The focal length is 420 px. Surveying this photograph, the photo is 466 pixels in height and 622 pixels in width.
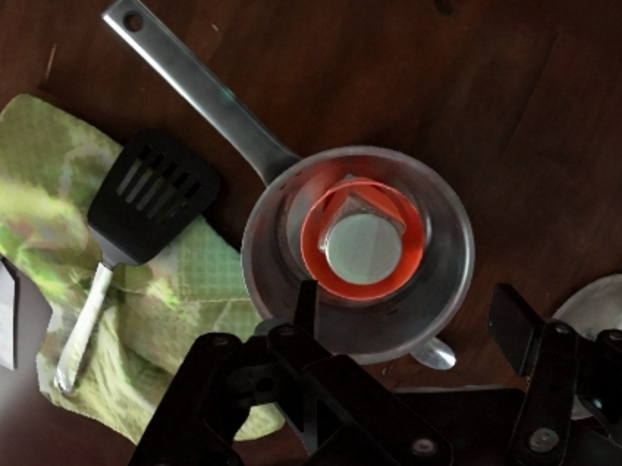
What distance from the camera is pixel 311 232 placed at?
0.283m

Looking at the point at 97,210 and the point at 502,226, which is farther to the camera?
the point at 502,226

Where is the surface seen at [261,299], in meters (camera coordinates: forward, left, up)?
(0.282, 0.034, -0.045)

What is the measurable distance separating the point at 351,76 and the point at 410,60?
0.157 feet

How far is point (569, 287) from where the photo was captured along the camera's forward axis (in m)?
0.349

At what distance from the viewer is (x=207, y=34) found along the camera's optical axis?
0.996ft

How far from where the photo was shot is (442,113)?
0.313 metres

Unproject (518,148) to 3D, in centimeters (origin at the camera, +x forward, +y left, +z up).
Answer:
(31.6, -17.2, 7.4)

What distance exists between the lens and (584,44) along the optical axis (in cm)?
28.3

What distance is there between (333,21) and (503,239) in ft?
0.762

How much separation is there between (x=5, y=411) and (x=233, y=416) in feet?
1.858

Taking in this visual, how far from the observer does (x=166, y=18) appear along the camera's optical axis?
0.300 m

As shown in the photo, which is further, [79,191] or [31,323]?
[31,323]

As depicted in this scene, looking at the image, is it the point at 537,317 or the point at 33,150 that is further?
the point at 33,150

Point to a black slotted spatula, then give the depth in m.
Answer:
[110, 219], 0.299 m

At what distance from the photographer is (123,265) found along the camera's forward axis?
32.9 centimetres

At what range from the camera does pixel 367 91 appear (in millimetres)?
312

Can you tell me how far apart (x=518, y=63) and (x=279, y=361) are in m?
0.310
